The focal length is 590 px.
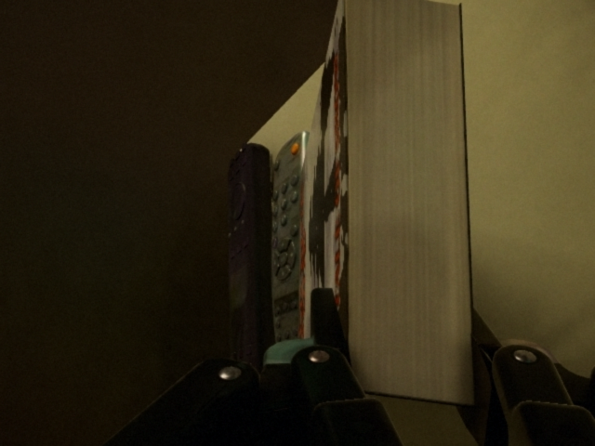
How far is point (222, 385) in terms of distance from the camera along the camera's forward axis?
0.112 m

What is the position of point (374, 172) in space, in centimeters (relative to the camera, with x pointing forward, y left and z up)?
(14.5, -1.9, 1.3)

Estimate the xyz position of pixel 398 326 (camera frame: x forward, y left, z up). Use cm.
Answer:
(13.6, -2.3, -2.4)

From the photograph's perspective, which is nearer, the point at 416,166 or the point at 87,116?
the point at 416,166

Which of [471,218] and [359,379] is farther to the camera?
[471,218]

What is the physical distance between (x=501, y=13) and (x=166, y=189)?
15.60 inches

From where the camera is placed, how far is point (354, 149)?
14.7 centimetres

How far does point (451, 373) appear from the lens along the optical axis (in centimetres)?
13.4

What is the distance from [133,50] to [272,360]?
524 millimetres

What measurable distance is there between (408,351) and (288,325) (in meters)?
0.204

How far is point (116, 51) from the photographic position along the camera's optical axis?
57.9 centimetres

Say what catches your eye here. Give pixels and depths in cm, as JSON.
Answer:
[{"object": "book", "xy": [416, 340], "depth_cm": 13.6}]

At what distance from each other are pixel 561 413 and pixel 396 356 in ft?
0.140

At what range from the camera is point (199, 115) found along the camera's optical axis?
60.2 centimetres

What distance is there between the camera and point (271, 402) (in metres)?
0.116

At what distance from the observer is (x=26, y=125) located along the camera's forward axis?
526 mm

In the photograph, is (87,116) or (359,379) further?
(87,116)

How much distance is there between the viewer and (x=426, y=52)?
155 millimetres
